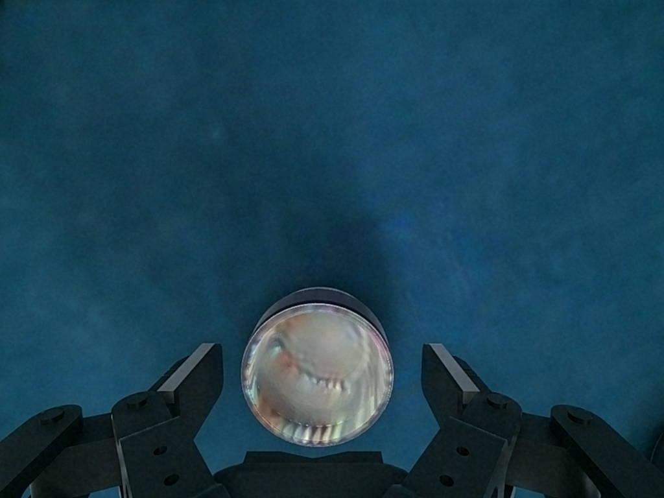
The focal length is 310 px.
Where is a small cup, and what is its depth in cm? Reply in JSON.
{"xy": [306, 394], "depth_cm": 15.4}
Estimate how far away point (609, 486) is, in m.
0.06
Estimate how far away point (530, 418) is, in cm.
8.9
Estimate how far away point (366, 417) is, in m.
0.13
